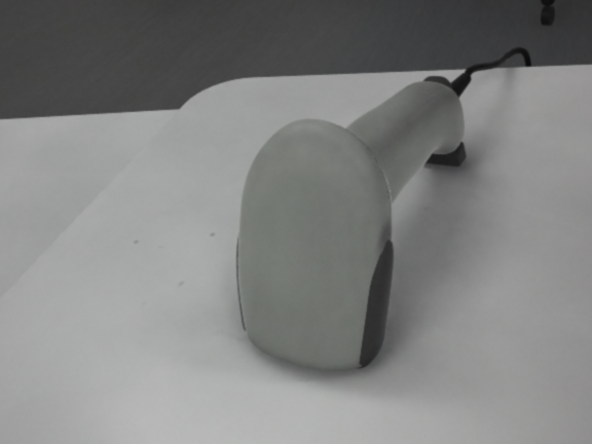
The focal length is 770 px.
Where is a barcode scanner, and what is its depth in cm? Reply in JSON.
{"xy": [313, 193], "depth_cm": 28.9}
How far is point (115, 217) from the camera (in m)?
0.446
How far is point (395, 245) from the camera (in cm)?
36.5
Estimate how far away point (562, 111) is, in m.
0.428
